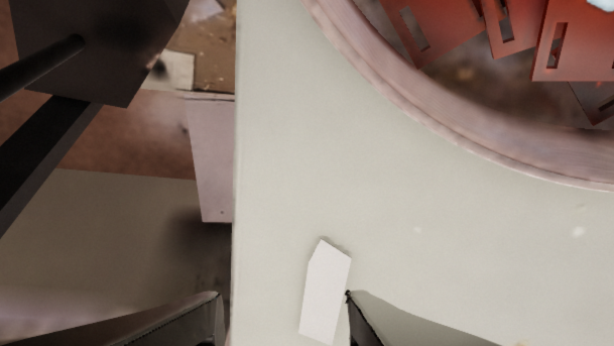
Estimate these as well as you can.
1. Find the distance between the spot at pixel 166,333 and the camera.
8.9 centimetres
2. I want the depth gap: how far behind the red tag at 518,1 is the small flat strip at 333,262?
6.5 centimetres
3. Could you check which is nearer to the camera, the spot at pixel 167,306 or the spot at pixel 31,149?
The spot at pixel 167,306
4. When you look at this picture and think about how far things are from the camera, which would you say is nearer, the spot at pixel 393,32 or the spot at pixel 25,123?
The spot at pixel 393,32
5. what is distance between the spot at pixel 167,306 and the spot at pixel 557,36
12.0 centimetres
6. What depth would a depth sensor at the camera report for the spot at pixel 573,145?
14.6 centimetres
